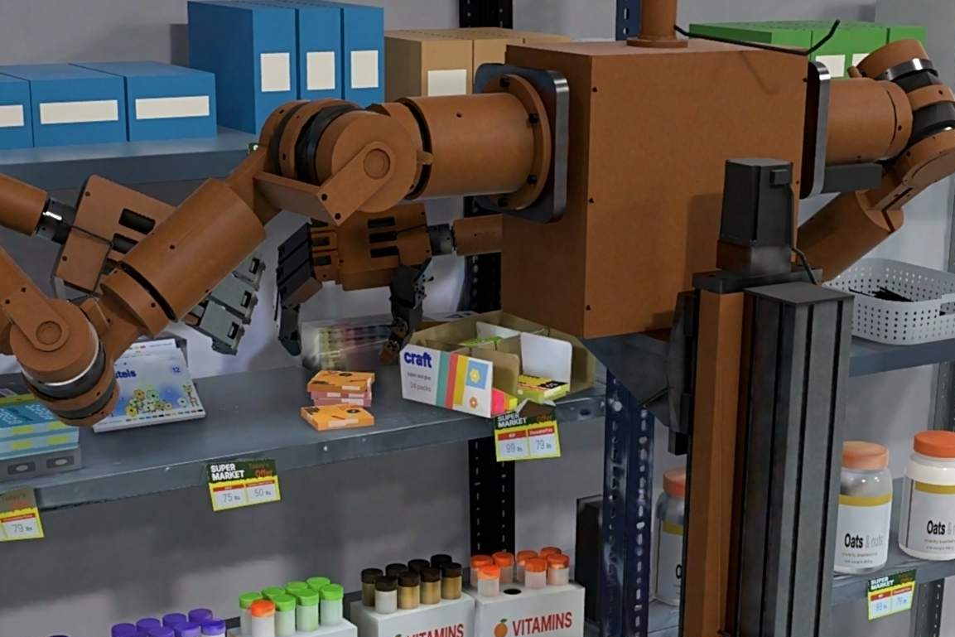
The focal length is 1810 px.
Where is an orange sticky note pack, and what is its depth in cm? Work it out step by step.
Location: (345, 380)
Edge pixels: (311, 380), (371, 384)
Size in the image = √((371 − 311)² + (384 − 380)²) = 60 px
Actual size ≈ 8.5 cm
Distance = focal length × actual size / size in the image = 1810 × 8.5 / 60 = 256.4 cm
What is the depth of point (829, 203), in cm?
229.1
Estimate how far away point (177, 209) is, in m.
1.774
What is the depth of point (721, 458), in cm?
190.3
